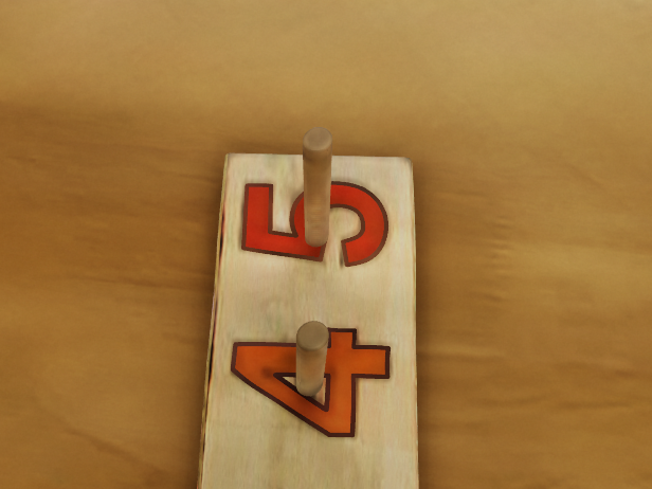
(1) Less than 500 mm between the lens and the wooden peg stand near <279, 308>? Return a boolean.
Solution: True
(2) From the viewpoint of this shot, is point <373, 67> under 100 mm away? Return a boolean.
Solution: False
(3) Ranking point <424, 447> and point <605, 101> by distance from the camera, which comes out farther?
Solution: Point <605, 101>.
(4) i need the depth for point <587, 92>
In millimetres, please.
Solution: 253 mm.
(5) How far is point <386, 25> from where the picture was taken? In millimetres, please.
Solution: 263 mm.
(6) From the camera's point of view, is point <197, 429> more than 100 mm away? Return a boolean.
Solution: True
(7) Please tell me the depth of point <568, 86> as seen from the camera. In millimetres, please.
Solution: 254 mm.
